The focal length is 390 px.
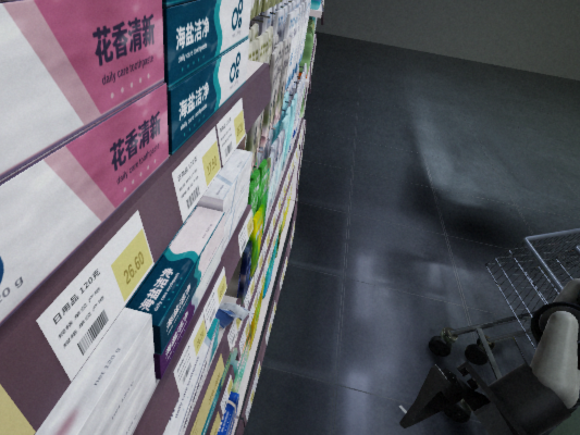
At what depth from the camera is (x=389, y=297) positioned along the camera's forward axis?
73.53 inches

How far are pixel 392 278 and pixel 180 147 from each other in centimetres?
181.6

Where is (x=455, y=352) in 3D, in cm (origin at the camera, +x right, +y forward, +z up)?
(69.0, 166.1, -56.6)

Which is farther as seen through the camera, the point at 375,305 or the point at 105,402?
the point at 375,305

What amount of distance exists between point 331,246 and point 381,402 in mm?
871

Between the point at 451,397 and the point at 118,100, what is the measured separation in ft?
1.49

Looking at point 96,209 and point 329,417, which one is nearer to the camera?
point 96,209

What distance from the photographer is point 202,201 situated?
1.672ft

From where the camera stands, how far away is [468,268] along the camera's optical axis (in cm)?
215.1

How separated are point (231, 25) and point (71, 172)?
0.25 metres

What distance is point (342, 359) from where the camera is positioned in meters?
1.54

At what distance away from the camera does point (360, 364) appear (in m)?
1.54

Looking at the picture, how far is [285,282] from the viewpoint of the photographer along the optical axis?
72.42 inches

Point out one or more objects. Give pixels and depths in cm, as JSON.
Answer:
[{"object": "toothpaste box", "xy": [194, 259], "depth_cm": 42.7}, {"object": "dark blue pack", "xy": [244, 288], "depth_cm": 81.7}]

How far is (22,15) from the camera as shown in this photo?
0.13 m

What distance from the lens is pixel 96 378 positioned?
0.28 meters

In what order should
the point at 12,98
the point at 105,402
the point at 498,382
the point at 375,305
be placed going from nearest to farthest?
the point at 12,98
the point at 105,402
the point at 498,382
the point at 375,305

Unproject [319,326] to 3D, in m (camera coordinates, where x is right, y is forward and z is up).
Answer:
(0.123, 1.656, -0.461)
